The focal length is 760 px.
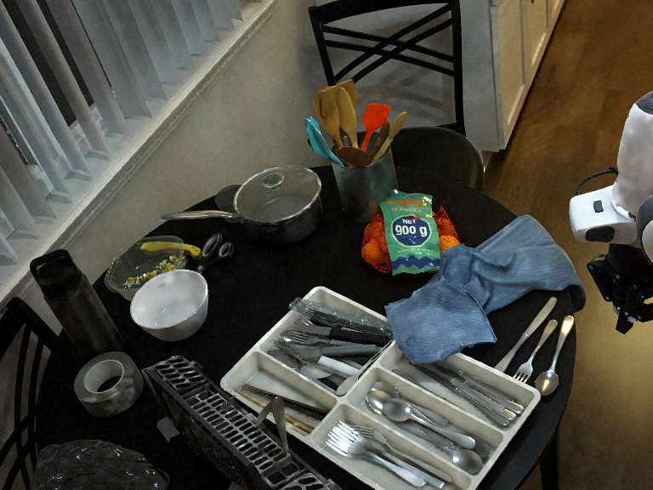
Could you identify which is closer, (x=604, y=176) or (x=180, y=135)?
(x=180, y=135)

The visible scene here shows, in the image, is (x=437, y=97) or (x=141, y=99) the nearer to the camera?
(x=141, y=99)

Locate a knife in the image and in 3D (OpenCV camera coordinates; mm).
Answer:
(502, 367), at (310, 216, 1344)

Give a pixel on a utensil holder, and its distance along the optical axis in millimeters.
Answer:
(374, 182), 1633 millimeters

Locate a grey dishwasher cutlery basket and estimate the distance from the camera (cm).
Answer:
(235, 440), 127.2 cm

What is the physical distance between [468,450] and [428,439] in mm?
70

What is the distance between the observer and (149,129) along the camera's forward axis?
6.348 feet

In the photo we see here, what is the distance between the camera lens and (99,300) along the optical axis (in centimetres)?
149.3

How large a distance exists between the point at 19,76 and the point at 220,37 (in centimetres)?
68.7

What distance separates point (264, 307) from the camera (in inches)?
62.41

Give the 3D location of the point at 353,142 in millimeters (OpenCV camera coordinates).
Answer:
(59, -225, 1682)

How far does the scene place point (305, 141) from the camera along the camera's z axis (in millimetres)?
2736

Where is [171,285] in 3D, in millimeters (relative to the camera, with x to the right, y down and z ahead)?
(-329, 86, 1622)

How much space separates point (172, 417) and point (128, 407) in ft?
0.755

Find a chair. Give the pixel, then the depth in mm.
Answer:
[451, 161], 2246 mm

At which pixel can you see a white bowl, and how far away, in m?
[164,305], 1.627 m

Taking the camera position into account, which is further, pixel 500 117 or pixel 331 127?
pixel 500 117

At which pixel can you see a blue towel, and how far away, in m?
[434, 321], 1.382 m

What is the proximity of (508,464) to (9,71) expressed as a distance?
4.301ft

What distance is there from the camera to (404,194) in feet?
5.481

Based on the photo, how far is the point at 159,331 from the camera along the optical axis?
4.922 feet

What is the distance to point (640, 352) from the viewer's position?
2.180 metres

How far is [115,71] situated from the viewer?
74.44 inches
